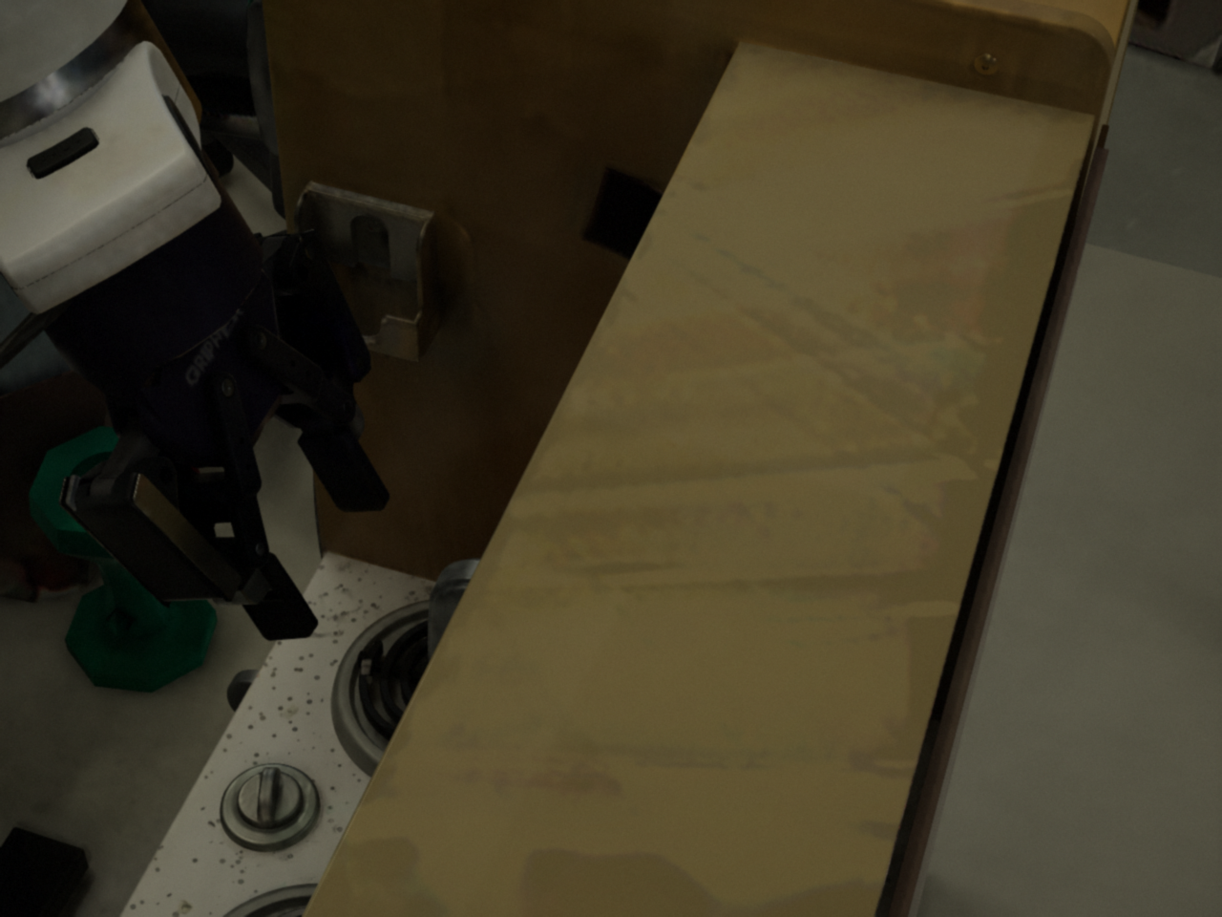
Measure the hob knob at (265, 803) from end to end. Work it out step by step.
True size ~ 3.5 cm
Opposite edges: (246, 823), (292, 777)
Apparent size = sqrt((292 - 246)**2 + (823 - 777)**2) = 65 px
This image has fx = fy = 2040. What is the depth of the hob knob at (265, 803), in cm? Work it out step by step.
Distance = focal length * true size / apparent size = 2040 * 3.5 / 65 = 109.8 cm
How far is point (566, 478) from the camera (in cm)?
69.6
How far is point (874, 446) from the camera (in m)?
0.710
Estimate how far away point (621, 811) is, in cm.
60.3
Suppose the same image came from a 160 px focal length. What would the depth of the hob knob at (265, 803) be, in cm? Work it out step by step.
Distance = focal length * true size / apparent size = 160 * 3.5 / 65 = 8.6 cm
